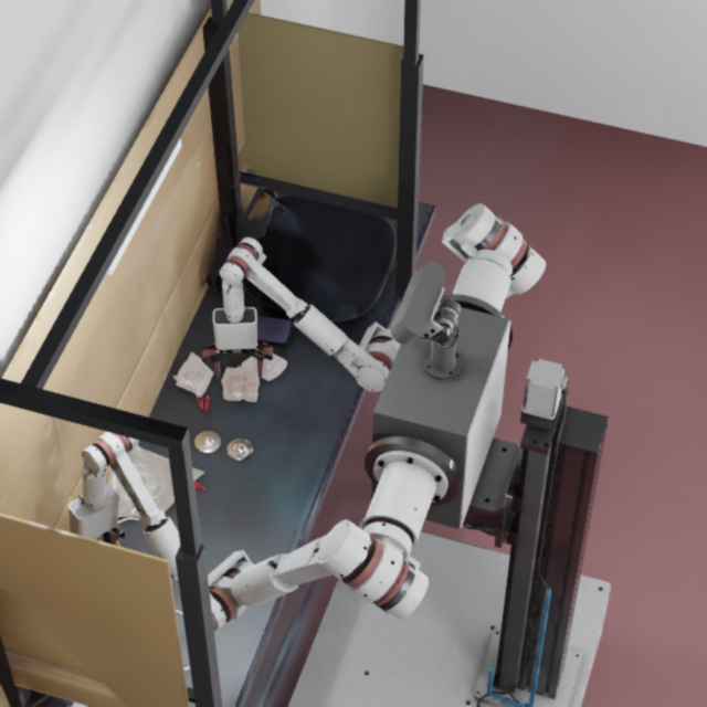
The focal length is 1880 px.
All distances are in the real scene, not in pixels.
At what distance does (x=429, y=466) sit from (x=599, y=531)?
1561mm

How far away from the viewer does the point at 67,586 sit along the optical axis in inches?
118.60

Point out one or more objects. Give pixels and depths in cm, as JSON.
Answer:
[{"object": "translucent bag", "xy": [241, 378], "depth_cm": 390.3}]

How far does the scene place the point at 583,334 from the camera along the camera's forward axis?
497.1cm

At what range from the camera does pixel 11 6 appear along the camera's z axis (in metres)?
2.883

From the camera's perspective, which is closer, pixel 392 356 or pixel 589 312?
pixel 392 356

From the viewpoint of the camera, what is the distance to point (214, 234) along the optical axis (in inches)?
159.19

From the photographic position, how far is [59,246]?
10.901 feet

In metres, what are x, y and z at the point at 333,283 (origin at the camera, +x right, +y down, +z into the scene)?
(-0.043, -0.149, 3.980)

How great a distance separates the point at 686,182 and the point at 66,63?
8.524ft

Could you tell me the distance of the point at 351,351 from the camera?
3.671 metres

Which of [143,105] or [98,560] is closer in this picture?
[98,560]

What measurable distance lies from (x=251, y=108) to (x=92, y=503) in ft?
3.255

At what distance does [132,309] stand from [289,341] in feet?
1.573

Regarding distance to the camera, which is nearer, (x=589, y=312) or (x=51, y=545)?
(x=51, y=545)

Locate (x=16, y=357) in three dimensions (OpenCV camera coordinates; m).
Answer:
(-0.559, 0.006, 3.109)

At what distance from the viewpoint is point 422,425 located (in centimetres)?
311.1

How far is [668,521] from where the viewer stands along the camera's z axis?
4594mm
